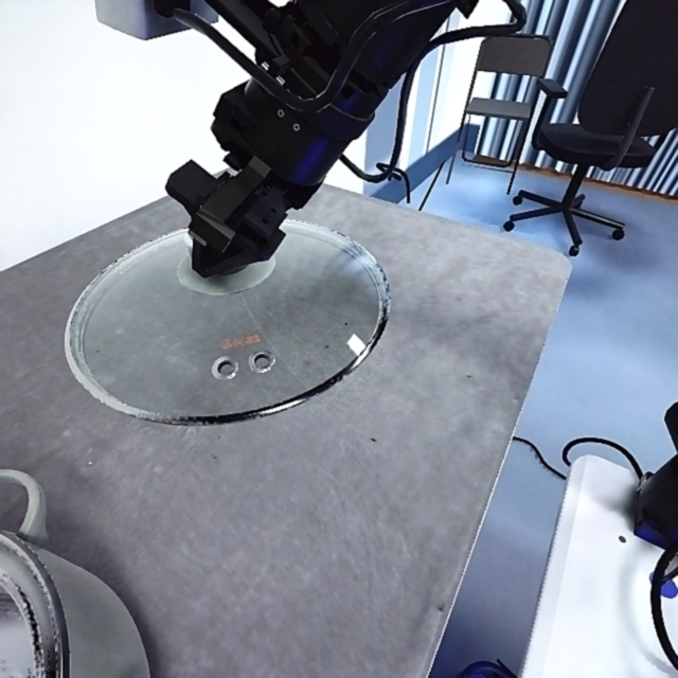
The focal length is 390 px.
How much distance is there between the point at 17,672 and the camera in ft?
0.803

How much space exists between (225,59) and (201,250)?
0.791 m

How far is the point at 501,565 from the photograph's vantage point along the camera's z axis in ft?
3.336

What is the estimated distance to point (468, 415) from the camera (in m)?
0.442

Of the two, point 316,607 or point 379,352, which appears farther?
point 379,352

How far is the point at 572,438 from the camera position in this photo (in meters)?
1.288

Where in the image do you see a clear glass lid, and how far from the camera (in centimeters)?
(318, 307), 26.6 centimeters

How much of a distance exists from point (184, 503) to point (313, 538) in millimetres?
125

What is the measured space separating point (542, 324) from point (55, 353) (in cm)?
65.0

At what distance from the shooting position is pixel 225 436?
0.418 metres

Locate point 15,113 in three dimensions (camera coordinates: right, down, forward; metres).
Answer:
(-0.464, -0.323, 0.565)

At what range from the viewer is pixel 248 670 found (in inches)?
11.14

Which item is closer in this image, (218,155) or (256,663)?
(256,663)

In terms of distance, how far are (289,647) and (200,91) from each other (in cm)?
92.1

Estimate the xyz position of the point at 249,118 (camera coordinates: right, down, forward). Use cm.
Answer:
(-4.2, -10.5, 18.7)

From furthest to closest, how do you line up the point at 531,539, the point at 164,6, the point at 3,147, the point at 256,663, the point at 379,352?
the point at 531,539 > the point at 3,147 > the point at 379,352 > the point at 256,663 > the point at 164,6

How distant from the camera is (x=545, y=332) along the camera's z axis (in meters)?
0.542

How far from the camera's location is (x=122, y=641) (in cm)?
23.7
